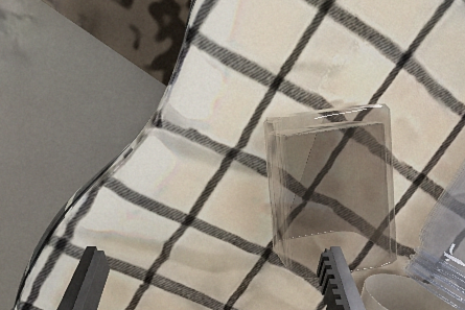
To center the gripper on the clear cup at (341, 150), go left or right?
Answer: right
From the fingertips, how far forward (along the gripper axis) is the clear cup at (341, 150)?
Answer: ~5.9 cm
